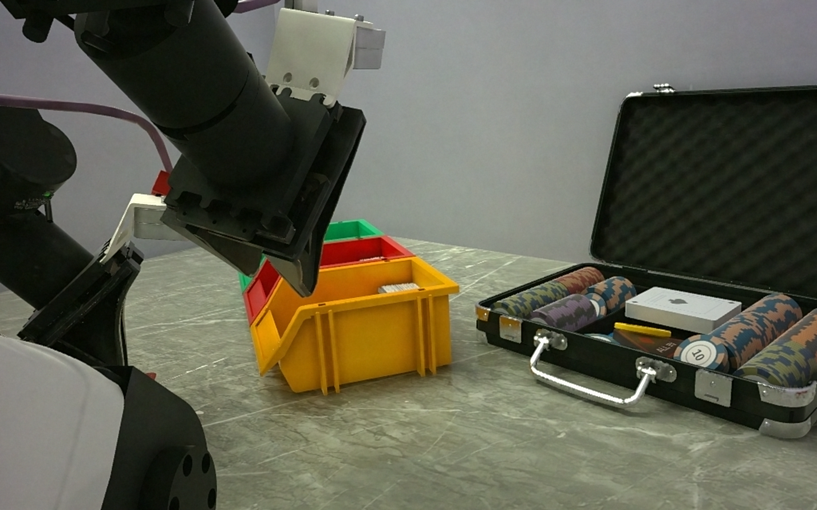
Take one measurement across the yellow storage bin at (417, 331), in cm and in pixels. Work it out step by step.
Actual span ≈ 18.0 cm
Edges: (253, 345), (449, 308)
Apparent span = √((449 − 253)² + (345 − 308)²) = 199 px
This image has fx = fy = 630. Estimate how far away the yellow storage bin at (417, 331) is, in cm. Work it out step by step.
Depth = focal length × actual span ÷ apparent span = 630 × 18.0 ÷ 199 = 57.0 cm
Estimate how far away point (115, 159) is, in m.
1.071
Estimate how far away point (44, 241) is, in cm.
46.9
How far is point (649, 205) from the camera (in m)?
0.741
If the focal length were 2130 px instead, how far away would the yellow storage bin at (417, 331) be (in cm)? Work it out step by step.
Depth = focal length × actual span ÷ apparent span = 2130 × 18.0 ÷ 199 = 192.7 cm
